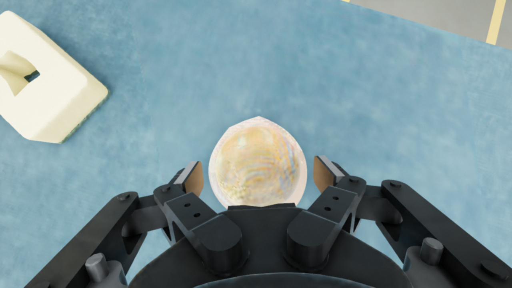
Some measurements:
What's the end-effector-frame vertical offset between the gripper's line and the spot at pixel 24,95?
Up 5.4 cm

gripper axis vs the spot at pixel 223,141: inside 2 cm? Yes or no?
No

To center the yellow sponge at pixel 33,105 on the gripper's axis, what sideways and vertical motion is required?
Left 18.9 cm; up 4.5 cm

distance gripper fingertips→the spot at pixel 61,49?
Around 22.9 cm

Question for the scene: gripper goes 9 cm ahead in its facing direction — is the spot at pixel 223,141 still beyond it? Yes or no?
No

